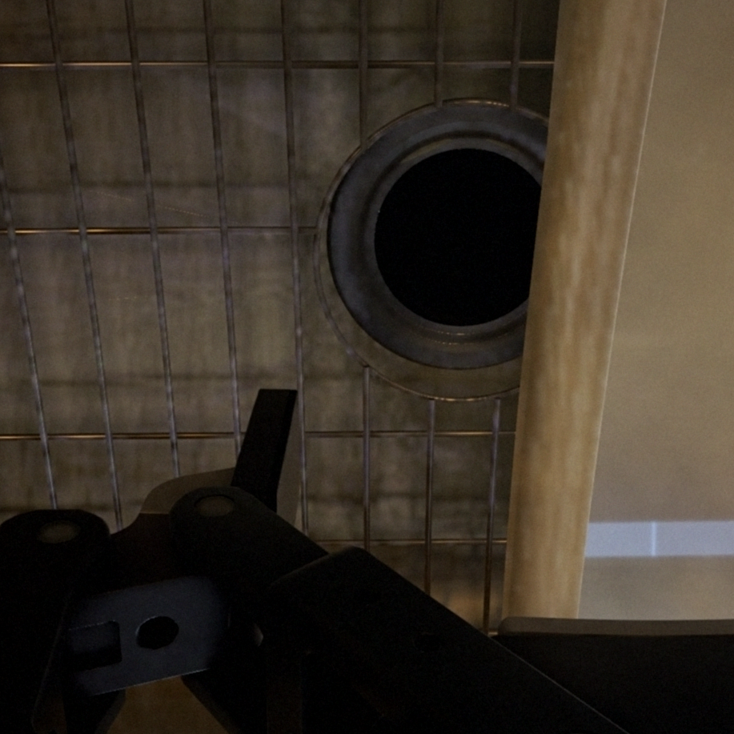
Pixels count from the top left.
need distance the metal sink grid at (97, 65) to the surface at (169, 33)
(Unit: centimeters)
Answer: 3.6 cm
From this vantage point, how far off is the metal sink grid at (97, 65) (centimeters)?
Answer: 30.9 cm
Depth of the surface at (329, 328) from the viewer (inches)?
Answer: 15.1 in
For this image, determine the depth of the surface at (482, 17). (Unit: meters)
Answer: 0.330 m
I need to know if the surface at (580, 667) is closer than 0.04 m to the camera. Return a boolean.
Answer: false
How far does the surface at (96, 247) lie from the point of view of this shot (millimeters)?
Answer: 365 mm
